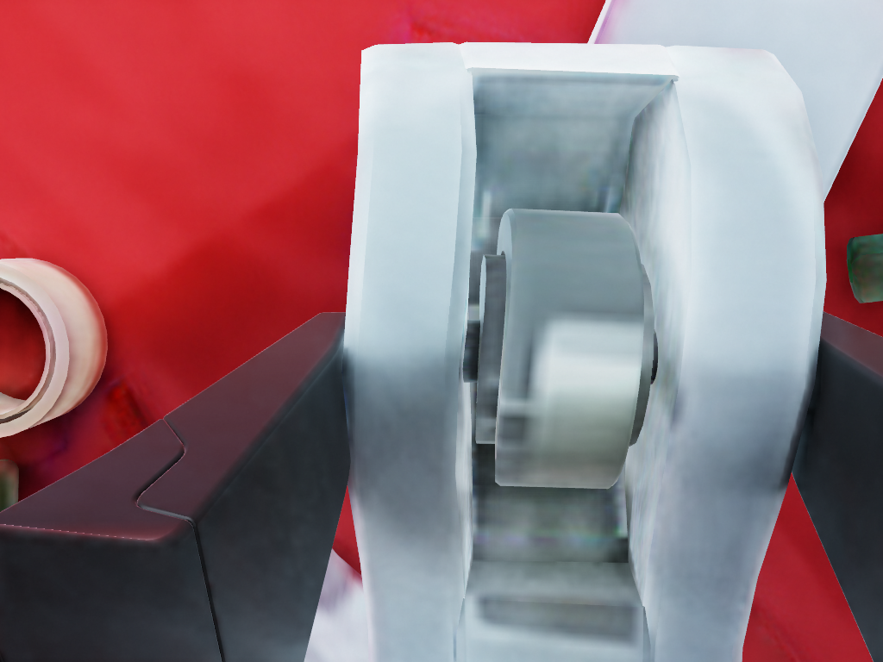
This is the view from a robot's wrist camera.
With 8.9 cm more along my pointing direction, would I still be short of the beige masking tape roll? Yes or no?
no

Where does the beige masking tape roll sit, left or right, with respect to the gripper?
left

